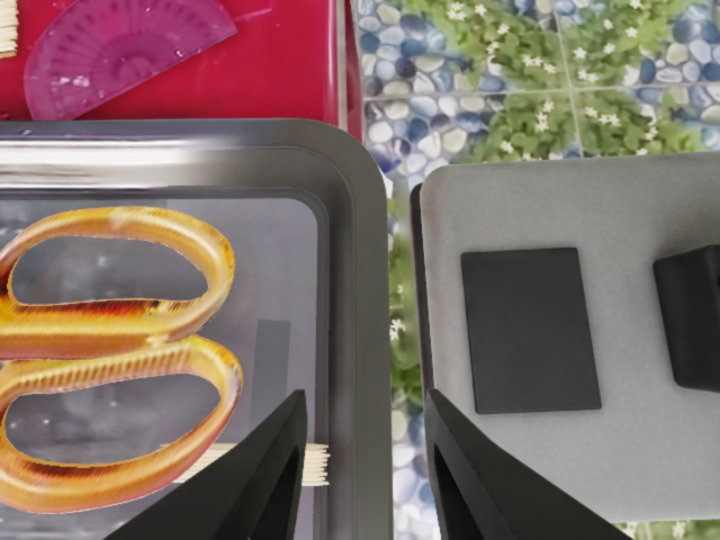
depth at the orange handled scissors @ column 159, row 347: 5 in
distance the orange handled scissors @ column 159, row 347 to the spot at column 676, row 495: 23 in
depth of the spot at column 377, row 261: 5 in
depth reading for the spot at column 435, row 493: 4 in
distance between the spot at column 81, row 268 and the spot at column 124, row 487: 3 in
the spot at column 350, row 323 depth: 5 in
